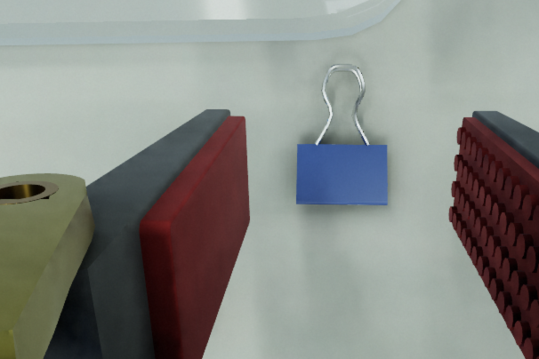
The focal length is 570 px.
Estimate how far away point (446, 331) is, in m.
0.197
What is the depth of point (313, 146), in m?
0.177
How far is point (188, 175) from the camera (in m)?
0.070
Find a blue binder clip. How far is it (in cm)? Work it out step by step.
Location: (349, 176)
Edges: (341, 64), (341, 204)
Size in the image = 204 - 64 = 140 px
True size ~ 4.2 cm
Distance from the camera = focal length * true size / size in the image = 570 * 4.2 / 140 = 17.1 cm
